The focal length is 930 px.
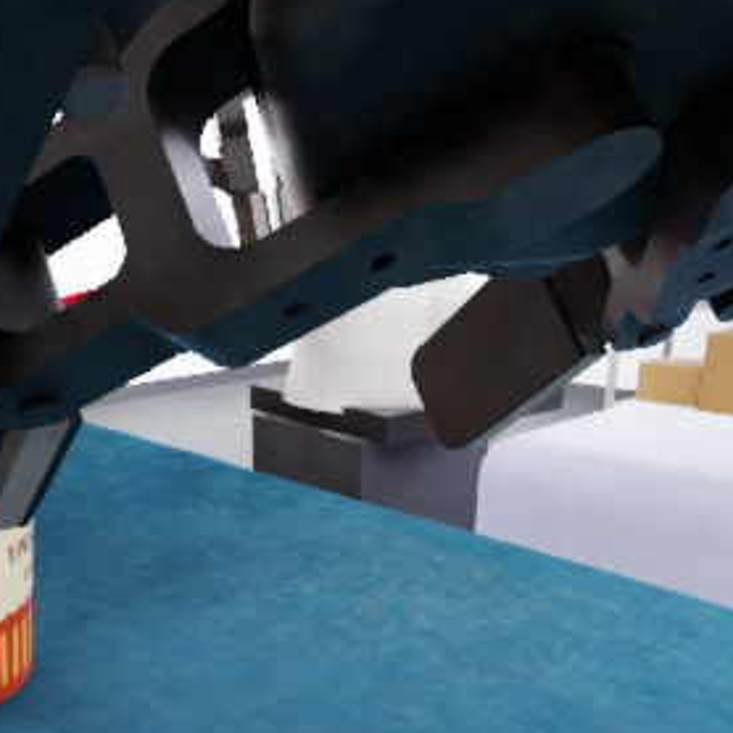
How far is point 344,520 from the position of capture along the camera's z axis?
51.5 centimetres

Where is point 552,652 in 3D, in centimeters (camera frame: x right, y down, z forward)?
(7.2, 11.3, 36.5)

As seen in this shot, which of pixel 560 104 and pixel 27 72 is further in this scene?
pixel 560 104

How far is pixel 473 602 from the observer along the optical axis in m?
0.410

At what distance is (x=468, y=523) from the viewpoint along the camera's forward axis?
79.2cm

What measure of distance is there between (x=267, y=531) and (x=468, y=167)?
430 millimetres

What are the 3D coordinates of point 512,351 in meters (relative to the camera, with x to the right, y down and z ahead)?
(0.025, -0.002, 0.170)

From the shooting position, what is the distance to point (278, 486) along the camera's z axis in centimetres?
57.8

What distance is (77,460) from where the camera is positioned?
63.1cm

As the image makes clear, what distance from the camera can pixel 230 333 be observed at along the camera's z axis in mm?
89

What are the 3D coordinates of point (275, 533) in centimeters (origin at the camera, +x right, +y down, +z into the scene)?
(-4.9, 9.0, 49.0)

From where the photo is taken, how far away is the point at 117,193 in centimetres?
9.2

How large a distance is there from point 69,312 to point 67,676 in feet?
0.909

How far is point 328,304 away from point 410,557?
1.262 feet

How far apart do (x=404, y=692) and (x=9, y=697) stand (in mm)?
144

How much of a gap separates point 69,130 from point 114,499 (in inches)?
18.68

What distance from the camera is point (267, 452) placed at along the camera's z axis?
2.578 ft

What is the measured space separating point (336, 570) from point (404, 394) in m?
0.294

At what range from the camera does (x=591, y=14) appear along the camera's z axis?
0.081m
